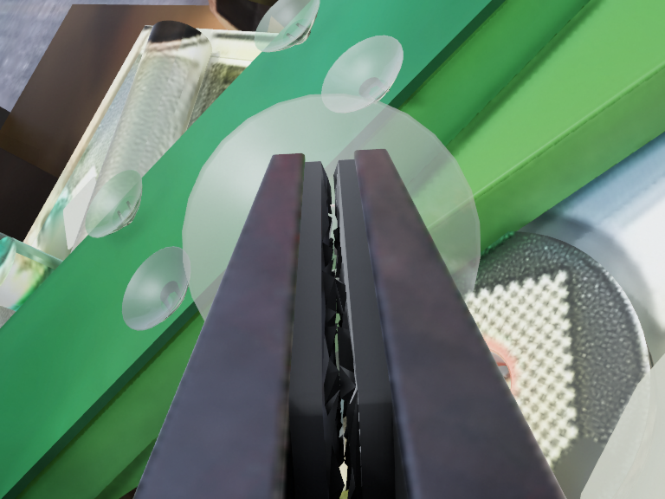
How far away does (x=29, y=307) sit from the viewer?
416 millimetres

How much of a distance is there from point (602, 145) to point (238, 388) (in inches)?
12.65

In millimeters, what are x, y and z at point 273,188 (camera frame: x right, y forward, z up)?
(-6, 78, 6)

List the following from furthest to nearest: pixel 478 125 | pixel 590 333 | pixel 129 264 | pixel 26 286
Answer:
pixel 26 286 > pixel 129 264 > pixel 478 125 > pixel 590 333

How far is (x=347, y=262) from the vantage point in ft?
0.199

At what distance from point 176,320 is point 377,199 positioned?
0.922 feet

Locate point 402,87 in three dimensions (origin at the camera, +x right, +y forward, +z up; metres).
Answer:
(0.031, 0.331, 0.073)

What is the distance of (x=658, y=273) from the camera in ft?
1.075

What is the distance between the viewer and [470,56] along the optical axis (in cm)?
34.0

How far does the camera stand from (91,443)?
0.360 metres

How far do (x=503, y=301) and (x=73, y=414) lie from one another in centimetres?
20.9

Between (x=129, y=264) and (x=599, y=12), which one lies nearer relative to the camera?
(x=599, y=12)

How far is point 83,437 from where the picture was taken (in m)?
0.356

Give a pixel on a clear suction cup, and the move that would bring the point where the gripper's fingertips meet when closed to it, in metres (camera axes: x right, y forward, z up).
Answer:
(158,299), offset (-0.082, 0.254, -0.024)

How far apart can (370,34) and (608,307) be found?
0.561ft

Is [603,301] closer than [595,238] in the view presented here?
Yes

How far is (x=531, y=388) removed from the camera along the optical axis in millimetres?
314

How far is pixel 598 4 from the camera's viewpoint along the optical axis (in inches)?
13.68
